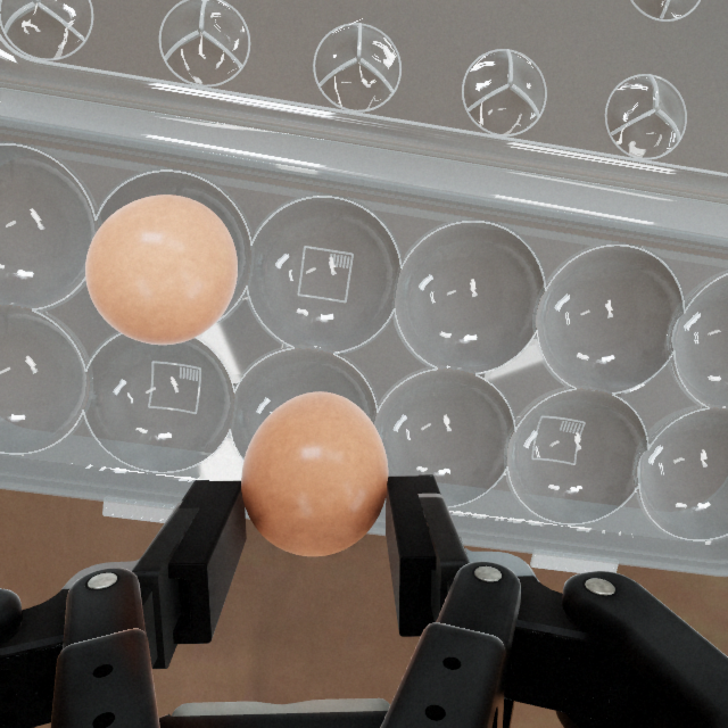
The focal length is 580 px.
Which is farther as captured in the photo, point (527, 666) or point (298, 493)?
point (298, 493)

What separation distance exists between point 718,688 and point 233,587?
183 mm

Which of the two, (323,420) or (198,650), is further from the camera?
(198,650)

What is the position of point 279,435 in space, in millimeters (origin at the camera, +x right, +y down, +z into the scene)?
(-22, 18, 149)

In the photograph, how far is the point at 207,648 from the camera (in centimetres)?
23.0

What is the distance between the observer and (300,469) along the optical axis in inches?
5.59

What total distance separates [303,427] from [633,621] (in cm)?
8.6

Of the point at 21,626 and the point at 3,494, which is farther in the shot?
the point at 3,494

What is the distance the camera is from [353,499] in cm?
14.4

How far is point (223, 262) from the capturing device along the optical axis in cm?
16.0

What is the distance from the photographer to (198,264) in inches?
5.97

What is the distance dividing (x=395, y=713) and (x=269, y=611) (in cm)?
17.3

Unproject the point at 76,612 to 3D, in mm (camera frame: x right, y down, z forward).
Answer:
(-47, 41, 95)

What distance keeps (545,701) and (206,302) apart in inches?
4.71

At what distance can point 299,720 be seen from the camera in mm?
76

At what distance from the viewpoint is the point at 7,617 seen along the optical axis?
95 millimetres

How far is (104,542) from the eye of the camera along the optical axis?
8.62 inches
